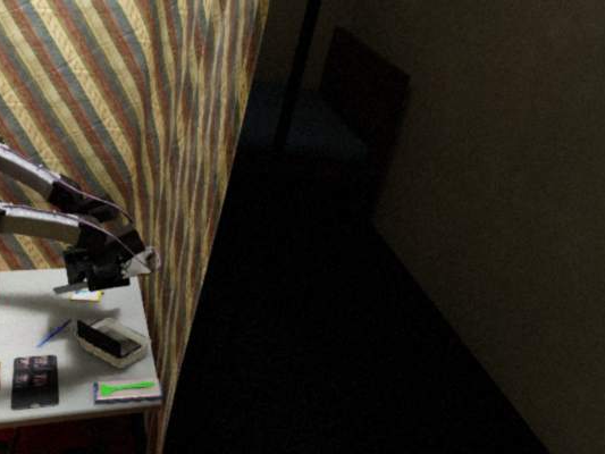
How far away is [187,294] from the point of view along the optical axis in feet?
5.789

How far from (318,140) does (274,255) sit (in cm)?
53.0

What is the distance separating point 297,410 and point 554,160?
3.598ft

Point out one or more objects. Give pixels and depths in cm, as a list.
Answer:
- black screwdriver bit case [45, 394]: 180.2 cm
- plastic box [123, 328]: 203.4 cm
- pale pink phone back cover [128, 395]: 181.2 cm
- black phone screen [98, 336]: 193.2 cm

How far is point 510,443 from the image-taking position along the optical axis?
2.459m

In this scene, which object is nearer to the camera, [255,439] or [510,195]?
[255,439]

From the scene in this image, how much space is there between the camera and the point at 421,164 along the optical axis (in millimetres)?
3195

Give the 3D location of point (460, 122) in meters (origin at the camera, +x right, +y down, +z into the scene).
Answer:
(0.595, -0.396, 2.949)

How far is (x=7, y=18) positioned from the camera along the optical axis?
2178 mm

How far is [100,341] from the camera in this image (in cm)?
193.3

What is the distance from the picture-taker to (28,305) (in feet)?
7.009

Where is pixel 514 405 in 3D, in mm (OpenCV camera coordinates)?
(671, 565, 2476)

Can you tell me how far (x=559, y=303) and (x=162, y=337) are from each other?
117.0 centimetres

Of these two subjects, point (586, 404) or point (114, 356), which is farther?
point (586, 404)

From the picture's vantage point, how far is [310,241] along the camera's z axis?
11.418 feet

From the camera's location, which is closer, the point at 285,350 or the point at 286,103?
the point at 286,103

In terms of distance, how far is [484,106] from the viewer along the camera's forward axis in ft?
9.215

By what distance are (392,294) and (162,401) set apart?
59.19 inches
